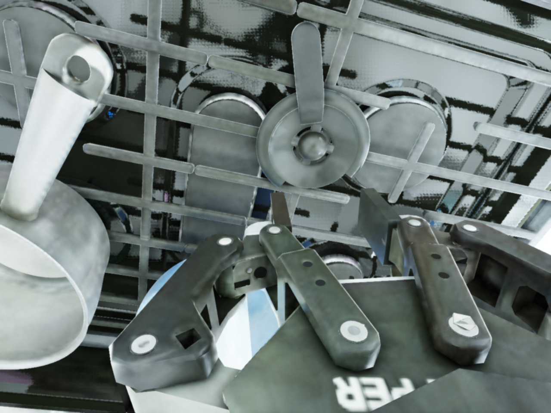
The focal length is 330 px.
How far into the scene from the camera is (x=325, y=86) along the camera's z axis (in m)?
0.282

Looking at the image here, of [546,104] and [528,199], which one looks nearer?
[546,104]

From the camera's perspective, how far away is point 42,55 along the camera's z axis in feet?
0.963

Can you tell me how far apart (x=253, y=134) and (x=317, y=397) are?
261 mm

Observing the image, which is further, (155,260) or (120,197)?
(155,260)

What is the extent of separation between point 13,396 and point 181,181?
1.153ft

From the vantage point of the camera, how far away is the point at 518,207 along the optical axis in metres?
0.402

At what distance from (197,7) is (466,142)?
32.1 cm

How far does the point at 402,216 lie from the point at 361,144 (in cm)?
17.2

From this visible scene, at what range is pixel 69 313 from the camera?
1.168 feet

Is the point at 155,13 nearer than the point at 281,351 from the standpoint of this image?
No

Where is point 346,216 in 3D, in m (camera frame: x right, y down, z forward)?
(0.093, 0.013, 0.432)

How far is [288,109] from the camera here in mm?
284

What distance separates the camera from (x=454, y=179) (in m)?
0.336

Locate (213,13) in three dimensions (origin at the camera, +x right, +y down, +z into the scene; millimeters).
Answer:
(-57, -177, 304)

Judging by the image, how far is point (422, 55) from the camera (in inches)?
12.97

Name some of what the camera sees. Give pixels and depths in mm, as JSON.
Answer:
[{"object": "metal saucepan", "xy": [45, 248], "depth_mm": 250}, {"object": "round lid", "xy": [277, 170], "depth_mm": 316}]

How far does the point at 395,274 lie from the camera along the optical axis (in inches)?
5.30
